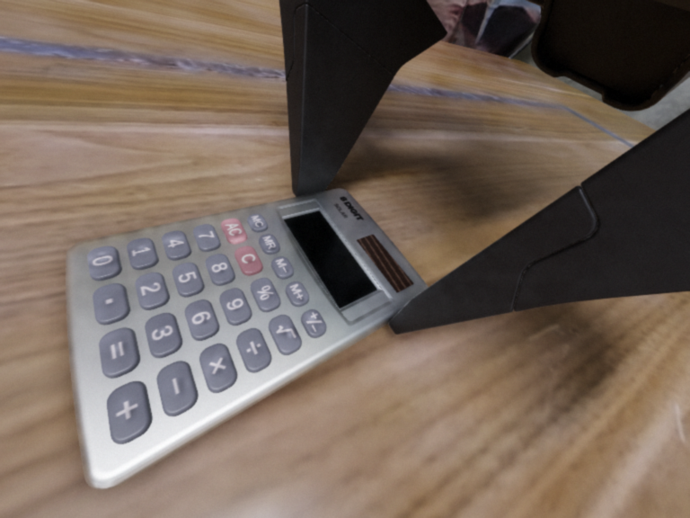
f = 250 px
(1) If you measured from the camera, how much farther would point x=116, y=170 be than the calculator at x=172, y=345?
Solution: 3.7 cm
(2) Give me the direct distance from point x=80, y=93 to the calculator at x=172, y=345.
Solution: 14.0 cm
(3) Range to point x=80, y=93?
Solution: 11.2 cm
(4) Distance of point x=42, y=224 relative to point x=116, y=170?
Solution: 2.9 cm
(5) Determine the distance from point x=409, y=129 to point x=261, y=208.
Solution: 14.0 cm
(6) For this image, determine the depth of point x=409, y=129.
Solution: 17.6 cm
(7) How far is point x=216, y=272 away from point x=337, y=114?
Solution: 6.1 cm
